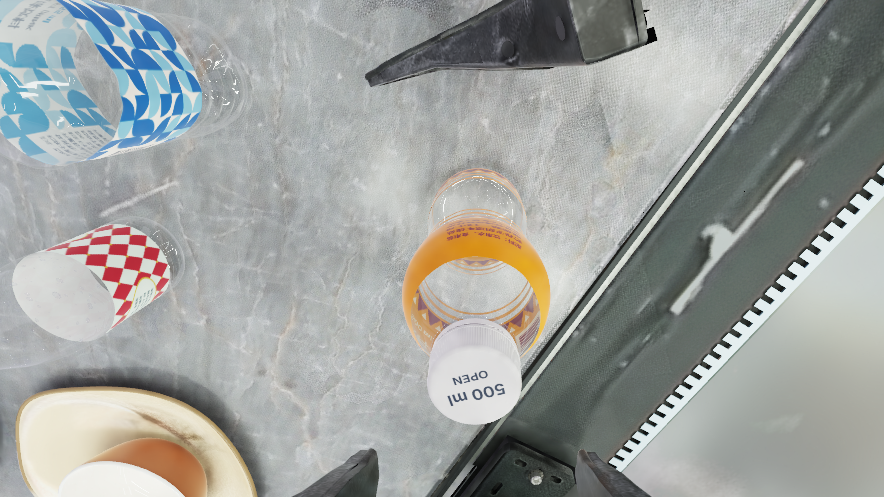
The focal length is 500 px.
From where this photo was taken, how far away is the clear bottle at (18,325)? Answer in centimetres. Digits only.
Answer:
24.9
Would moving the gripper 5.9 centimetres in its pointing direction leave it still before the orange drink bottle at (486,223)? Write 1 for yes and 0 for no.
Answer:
1
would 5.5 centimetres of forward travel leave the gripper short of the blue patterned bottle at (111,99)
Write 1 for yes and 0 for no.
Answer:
1
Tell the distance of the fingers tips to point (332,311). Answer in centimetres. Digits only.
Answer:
27.5
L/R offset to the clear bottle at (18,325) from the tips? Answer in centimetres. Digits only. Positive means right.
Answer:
-22.8
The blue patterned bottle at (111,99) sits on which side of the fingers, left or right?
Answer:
left
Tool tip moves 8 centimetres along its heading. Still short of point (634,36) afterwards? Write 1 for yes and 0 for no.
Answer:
0
